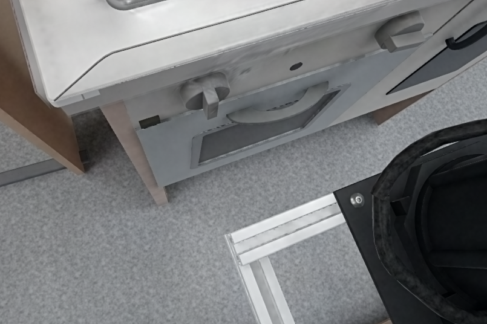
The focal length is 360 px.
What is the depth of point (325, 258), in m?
0.880
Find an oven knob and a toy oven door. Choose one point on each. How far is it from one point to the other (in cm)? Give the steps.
Oven knob: pixel (212, 86), depth ≈ 27.2 cm
Toy oven door: pixel (258, 130), depth ≈ 51.1 cm
Gap across the image ≈ 6.0 cm
Depth gap = 51.1 − 27.2 = 23.9 cm
Straight-line distance = √(gap across the image² + depth gap²) = √(6.0² + 23.9²) = 24.6 cm
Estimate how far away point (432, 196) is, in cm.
20.4
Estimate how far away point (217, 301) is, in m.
0.829
